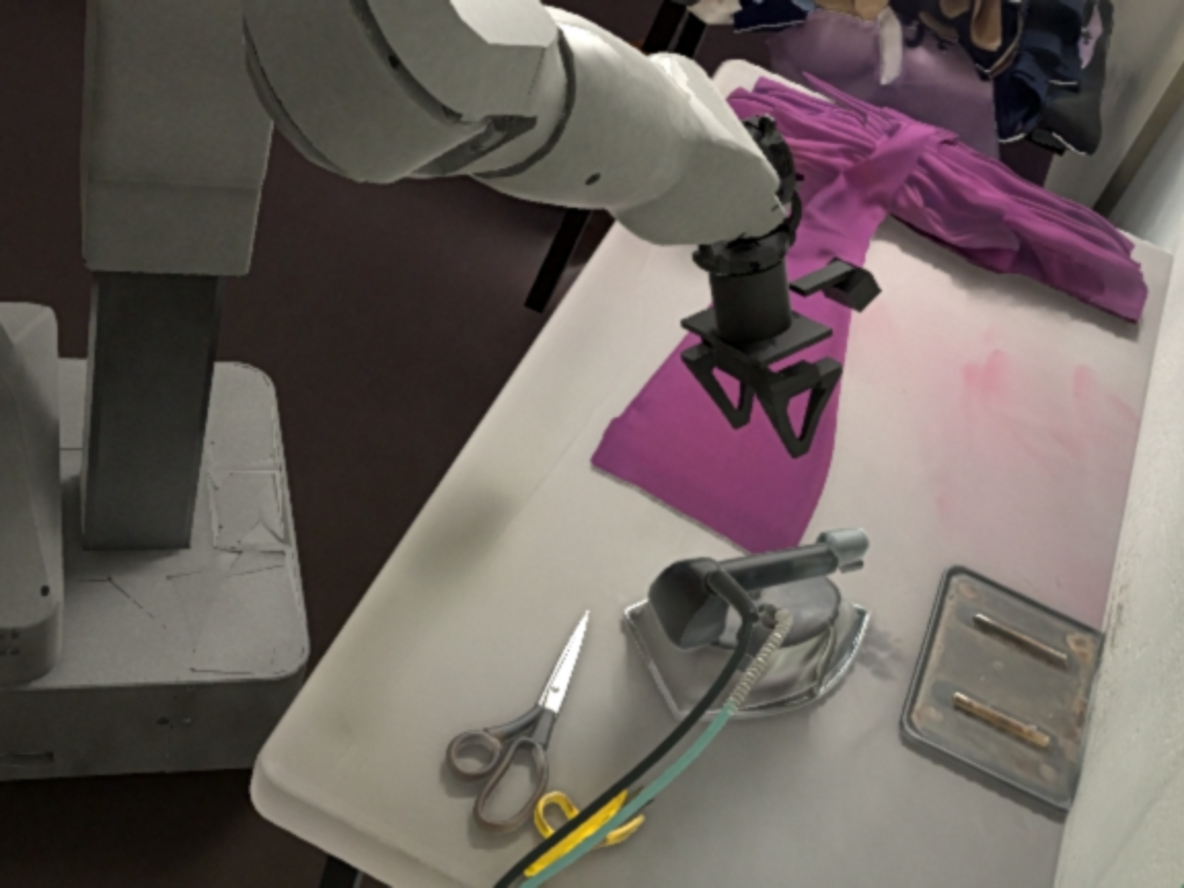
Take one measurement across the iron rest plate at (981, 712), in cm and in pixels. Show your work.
Actual size ~ 15.6 cm
Edge pixels: (921, 646), (1085, 724)
Size in pixels = sqrt((1085 - 921)**2 + (724 - 646)**2) = 182 px
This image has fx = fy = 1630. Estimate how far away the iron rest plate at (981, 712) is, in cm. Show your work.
Depth = focal length * actual size / size in pixels = 1630 * 15.6 / 182 = 139.7 cm
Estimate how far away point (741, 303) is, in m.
1.18
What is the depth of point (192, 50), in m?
1.38
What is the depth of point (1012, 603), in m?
1.50
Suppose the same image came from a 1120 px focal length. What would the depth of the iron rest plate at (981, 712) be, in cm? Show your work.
Depth = focal length * actual size / size in pixels = 1120 * 15.6 / 182 = 96.0 cm
